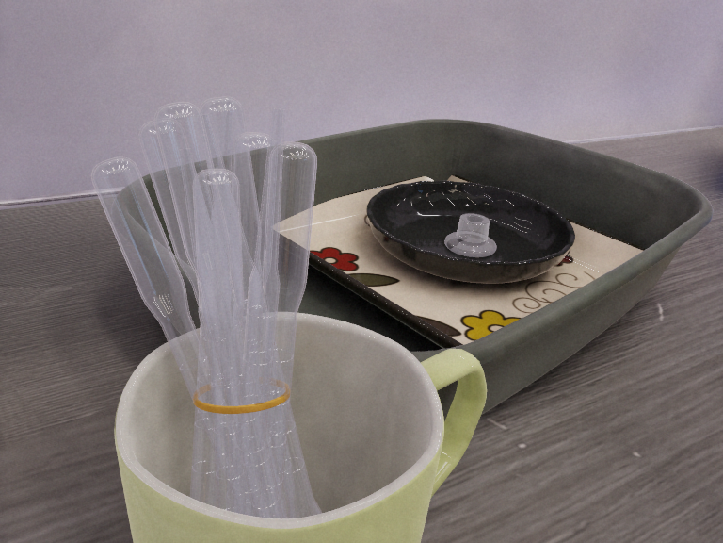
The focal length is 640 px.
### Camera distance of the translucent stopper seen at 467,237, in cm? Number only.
46.2

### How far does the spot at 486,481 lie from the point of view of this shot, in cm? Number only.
28.8

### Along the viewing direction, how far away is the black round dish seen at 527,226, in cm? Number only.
50.6

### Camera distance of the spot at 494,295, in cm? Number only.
42.4

